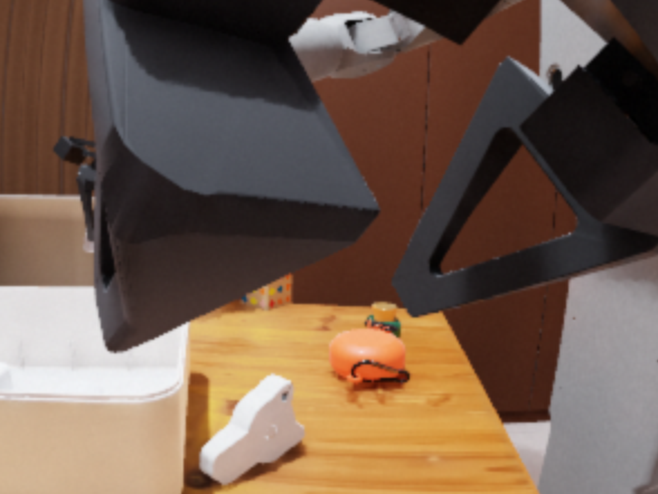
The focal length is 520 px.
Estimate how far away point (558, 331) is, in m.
1.72
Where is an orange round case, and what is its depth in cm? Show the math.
Pixel: (381, 352)
Edges: (329, 349), (404, 352)
Size in pixels = √((404 − 329)² + (352 − 349)²) = 75 px
Actual size ≈ 7.6 cm
Depth = focal length × actual size ÷ size in pixels = 520 × 7.6 ÷ 75 = 52.7 cm
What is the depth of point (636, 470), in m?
0.42
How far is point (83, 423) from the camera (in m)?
0.26
